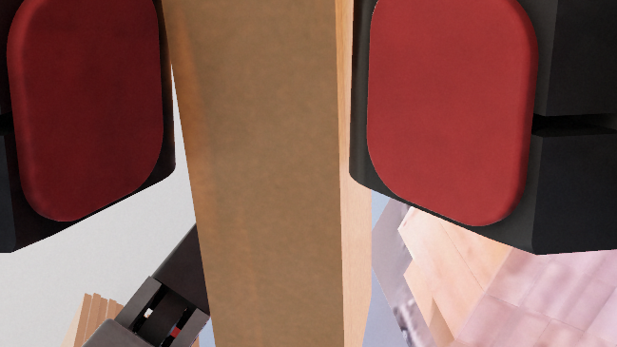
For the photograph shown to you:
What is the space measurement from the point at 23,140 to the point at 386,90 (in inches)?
2.13

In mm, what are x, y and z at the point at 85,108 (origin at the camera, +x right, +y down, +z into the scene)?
(-32, -9, 126)

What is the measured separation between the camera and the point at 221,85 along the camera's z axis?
0.147m

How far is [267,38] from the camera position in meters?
0.140

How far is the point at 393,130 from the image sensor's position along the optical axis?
136 mm

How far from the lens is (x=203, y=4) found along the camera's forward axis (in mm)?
138

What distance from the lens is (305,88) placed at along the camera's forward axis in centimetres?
14.4

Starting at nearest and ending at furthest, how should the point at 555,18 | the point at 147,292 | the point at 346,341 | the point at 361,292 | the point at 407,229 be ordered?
the point at 555,18 < the point at 346,341 < the point at 361,292 < the point at 147,292 < the point at 407,229

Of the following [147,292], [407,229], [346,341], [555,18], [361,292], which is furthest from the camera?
[407,229]

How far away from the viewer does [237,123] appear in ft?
0.495

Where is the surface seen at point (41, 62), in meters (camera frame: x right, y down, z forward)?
(-0.036, -0.015, 0.117)

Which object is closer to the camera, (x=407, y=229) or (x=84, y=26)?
(x=84, y=26)

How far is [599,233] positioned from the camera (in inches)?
4.91

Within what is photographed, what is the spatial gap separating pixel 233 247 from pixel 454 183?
56mm

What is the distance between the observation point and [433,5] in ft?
0.408

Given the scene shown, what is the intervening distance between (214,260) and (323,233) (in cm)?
2.4

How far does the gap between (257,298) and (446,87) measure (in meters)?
0.070

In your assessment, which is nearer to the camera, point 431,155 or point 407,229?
point 431,155

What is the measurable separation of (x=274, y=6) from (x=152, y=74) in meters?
0.022

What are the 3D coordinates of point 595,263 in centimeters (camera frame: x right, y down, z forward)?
(19.7, 6.2, 61.0)

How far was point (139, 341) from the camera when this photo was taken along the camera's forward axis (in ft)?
1.457

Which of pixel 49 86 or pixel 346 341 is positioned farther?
pixel 346 341
